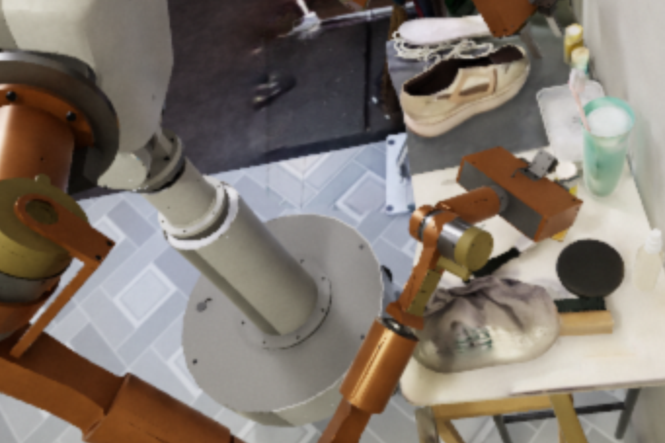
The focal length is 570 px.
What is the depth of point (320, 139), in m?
2.37
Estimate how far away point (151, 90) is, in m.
0.77
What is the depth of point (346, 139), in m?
2.34
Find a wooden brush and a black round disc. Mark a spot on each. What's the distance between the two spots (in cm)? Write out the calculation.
Wooden brush: at (584, 322), depth ≈ 80.1 cm
Black round disc: at (587, 262), depth ≈ 85.6 cm
Offset across the image ≈ 8.2 cm
Depth offset = 85.6 - 80.1 = 5.5 cm
Distance = √(offset across the image² + depth offset²) = √(8.2² + 5.5²) = 9.9 cm
